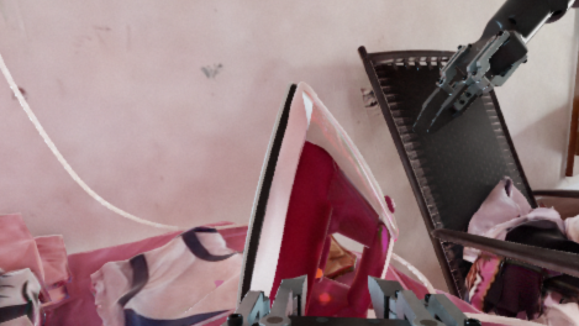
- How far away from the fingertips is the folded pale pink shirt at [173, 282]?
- 28.3 cm
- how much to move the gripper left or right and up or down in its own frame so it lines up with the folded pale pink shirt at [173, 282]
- left: 19.8 cm, down: 6.2 cm
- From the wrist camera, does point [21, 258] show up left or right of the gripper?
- left
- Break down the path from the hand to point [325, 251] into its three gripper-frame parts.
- left: 0.8 cm, up: 0.8 cm, forward: 5.4 cm
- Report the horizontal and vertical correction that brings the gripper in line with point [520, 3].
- right: 19.9 cm, up: 25.4 cm
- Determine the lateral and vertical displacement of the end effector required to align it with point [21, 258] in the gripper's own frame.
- left: 35.9 cm, down: 2.4 cm
